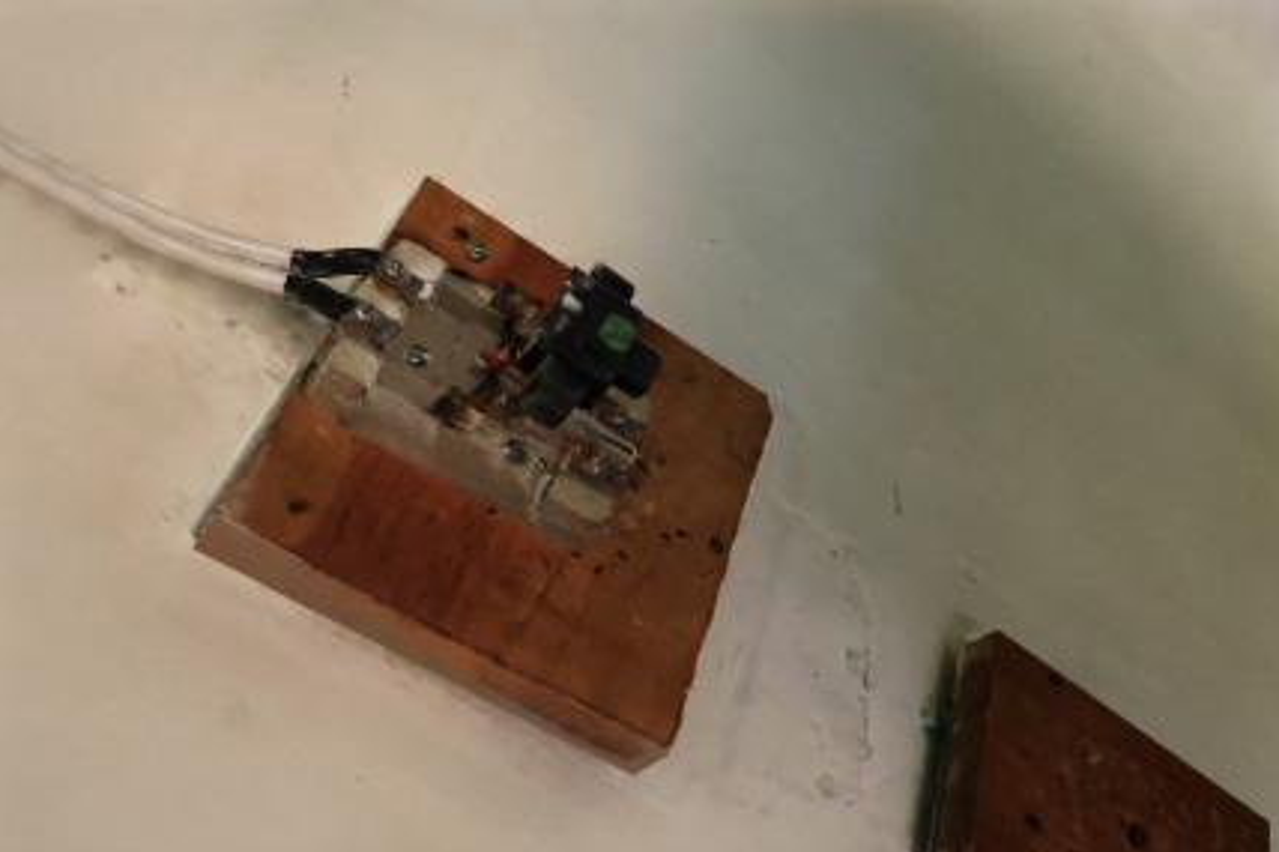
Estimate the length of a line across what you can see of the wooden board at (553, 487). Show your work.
Actual size ≈ 12.7 cm
Opposite edges: (309, 361), (725, 577)
Size in the image = √((725 - 309)² + (577 - 361)²) = 469 px
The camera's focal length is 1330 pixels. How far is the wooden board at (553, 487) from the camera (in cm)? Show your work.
Depth = focal length · actual size / size in the image = 1330 · 12.7 / 469 = 36.0 cm
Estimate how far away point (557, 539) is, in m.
0.353
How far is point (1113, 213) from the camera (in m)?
0.674
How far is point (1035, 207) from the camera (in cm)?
63.0
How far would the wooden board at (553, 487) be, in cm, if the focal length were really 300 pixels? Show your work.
Depth = focal length · actual size / size in the image = 300 · 12.7 / 469 = 8.1 cm
